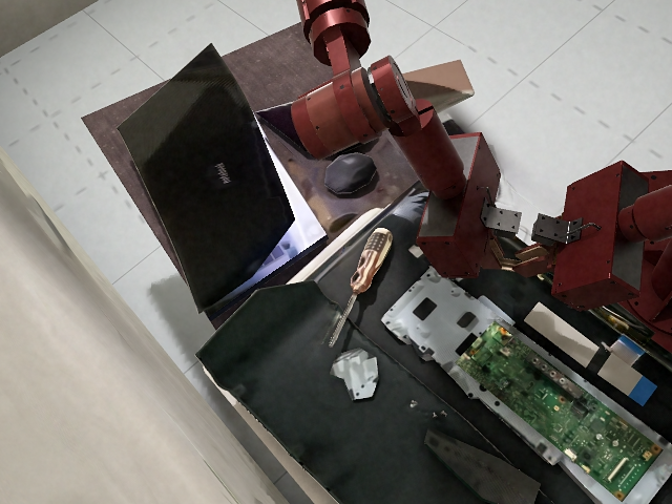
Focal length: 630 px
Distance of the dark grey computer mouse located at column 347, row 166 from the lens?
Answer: 118.1 cm
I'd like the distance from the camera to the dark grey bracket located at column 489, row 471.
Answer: 72.7 cm
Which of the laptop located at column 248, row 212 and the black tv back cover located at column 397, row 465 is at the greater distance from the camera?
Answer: The laptop
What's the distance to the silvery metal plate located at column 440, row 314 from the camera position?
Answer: 84.1 cm
